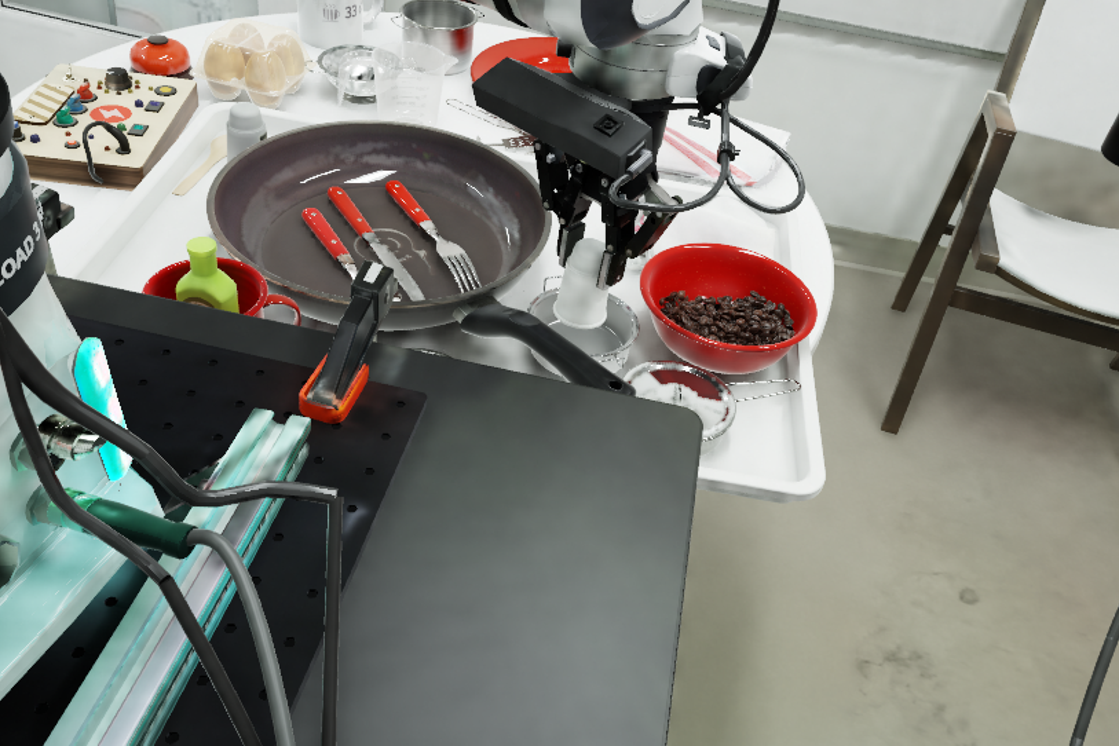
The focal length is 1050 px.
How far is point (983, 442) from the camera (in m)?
2.078
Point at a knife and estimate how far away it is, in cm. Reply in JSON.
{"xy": [337, 193], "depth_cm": 104.5}
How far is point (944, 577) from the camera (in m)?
1.785
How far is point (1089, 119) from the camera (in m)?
2.058
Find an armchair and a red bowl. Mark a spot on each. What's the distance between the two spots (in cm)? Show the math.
Armchair: pixel (1077, 80), depth ~ 203.6 cm
Red bowl: pixel (710, 273), depth ~ 101.5 cm
Gap across the image ~ 92.6 cm
Depth gap = 203.6 - 101.5 = 102.1 cm
Total distance = sqrt(gap across the image**2 + depth gap**2) = sqrt(92.6**2 + 102.1**2) = 137.8 cm
